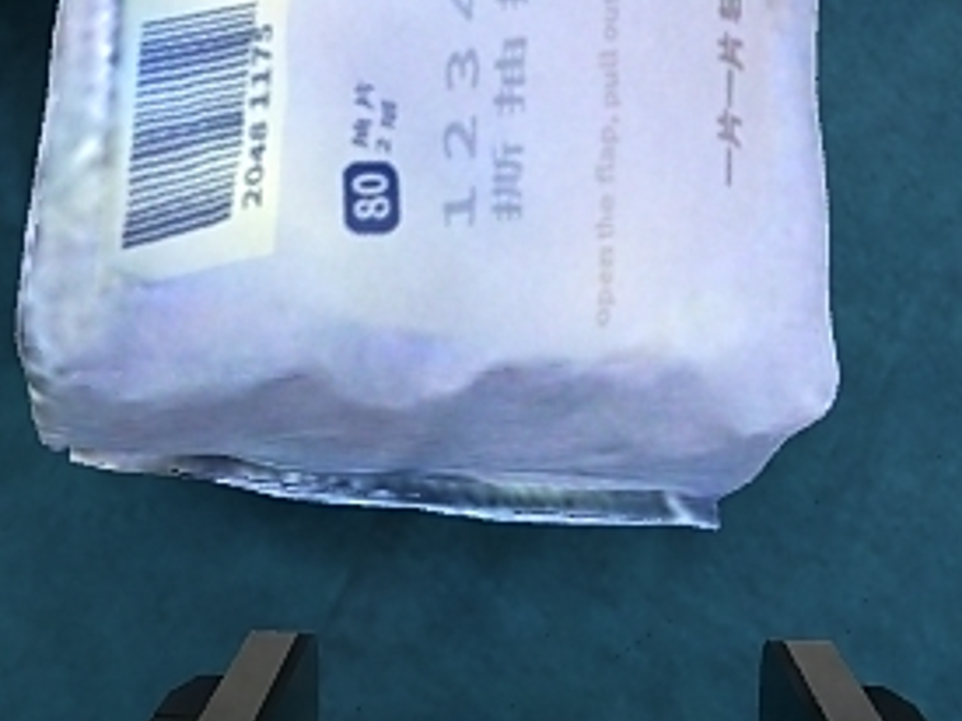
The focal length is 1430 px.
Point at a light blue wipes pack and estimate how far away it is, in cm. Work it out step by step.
Pixel: (460, 106)
Opposite edges: (49, 96), (814, 96)
Apparent span = 814 - 49 = 765 px
Actual span ~ 9.9 cm
Distance from the camera = focal length * actual span / apparent span = 1430 * 9.9 / 765 = 18.5 cm
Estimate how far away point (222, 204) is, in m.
0.178
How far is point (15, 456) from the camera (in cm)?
25.8
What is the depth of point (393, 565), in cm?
27.3
